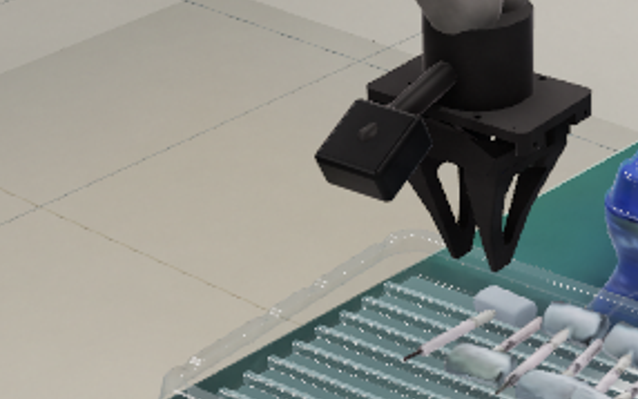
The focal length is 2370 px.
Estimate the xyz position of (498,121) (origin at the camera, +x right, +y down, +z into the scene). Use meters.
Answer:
(0.090, -0.039, 1.179)

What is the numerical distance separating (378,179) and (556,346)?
0.588 feet

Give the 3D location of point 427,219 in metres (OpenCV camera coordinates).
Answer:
(0.138, 0.026, 3.017)

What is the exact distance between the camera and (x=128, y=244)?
3.000 m

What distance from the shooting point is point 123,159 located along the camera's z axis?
3219 mm

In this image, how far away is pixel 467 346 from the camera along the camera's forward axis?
124.4 centimetres

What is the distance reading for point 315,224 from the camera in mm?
3022

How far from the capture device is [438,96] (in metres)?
1.177

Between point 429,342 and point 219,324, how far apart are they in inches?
61.34

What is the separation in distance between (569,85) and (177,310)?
166.6 centimetres

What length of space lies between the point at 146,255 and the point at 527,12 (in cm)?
181.9

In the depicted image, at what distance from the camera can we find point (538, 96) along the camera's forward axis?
1203mm

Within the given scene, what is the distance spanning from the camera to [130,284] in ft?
9.536

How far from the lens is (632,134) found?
126.29 inches

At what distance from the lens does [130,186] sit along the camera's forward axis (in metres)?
3.146

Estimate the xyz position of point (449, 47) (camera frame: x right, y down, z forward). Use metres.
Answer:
(0.065, -0.076, 1.180)
